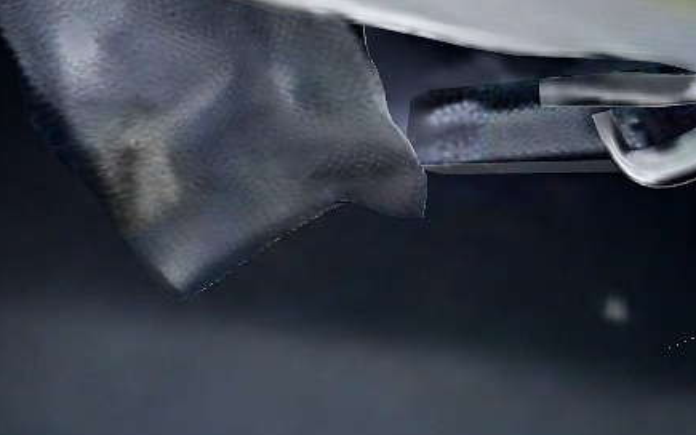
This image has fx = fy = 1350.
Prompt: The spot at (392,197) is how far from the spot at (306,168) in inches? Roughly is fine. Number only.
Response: 3

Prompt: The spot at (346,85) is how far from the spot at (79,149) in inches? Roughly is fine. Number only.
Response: 8

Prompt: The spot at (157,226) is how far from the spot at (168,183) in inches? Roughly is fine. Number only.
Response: 1

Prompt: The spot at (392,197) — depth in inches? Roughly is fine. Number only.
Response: 28

